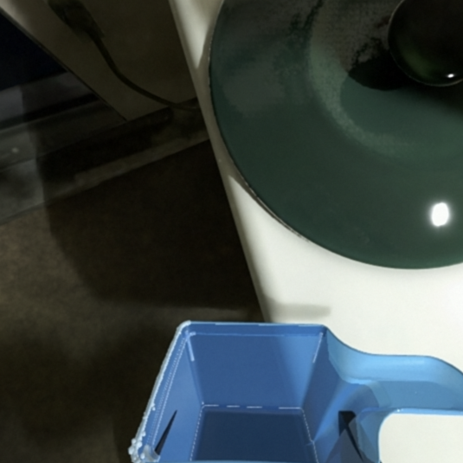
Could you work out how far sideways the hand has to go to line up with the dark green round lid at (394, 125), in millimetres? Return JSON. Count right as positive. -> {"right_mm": 79}
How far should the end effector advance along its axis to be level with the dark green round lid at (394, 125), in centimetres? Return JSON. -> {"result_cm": 1.6}
